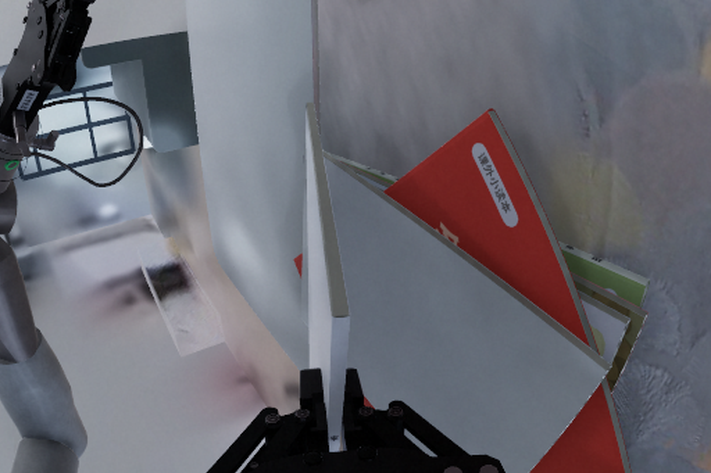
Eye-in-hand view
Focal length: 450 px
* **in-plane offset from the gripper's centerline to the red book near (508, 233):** 7.4 cm right, 5.5 cm up.
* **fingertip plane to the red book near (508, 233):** 1.3 cm.
